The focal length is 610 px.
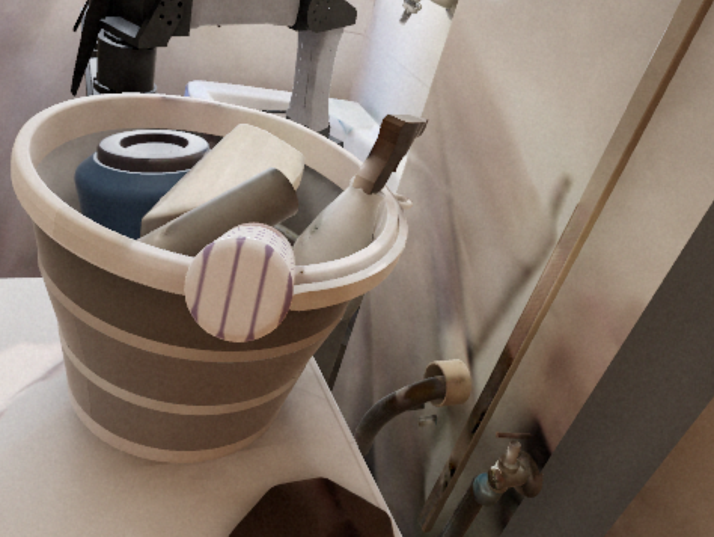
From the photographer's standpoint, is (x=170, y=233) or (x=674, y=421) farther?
(x=674, y=421)

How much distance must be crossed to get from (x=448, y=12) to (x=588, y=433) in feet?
2.440

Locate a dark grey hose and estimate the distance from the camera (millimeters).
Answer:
(413, 392), 663 millimeters

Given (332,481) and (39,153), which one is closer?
(39,153)

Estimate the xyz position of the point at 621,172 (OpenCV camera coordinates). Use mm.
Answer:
(212, -77, 483)

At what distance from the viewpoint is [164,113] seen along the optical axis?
0.596m

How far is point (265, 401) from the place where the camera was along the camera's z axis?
529mm

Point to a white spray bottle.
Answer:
[365, 198]

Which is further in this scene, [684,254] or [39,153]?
[39,153]

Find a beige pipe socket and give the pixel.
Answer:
[460, 388]

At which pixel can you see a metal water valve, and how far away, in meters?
(497,483), 0.568 meters

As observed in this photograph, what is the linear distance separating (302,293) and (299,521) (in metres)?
0.217

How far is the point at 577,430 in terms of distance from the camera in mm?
544

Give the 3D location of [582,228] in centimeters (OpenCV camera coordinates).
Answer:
(19.0, -3.4, 51.0)

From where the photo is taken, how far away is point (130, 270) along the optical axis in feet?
1.250

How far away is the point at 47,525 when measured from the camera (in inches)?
18.43

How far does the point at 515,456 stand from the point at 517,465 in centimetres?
1.1

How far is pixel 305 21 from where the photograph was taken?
2.790ft

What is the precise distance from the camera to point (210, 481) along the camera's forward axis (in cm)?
53.4

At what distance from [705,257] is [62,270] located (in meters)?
0.468

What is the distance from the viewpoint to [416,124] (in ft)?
1.746
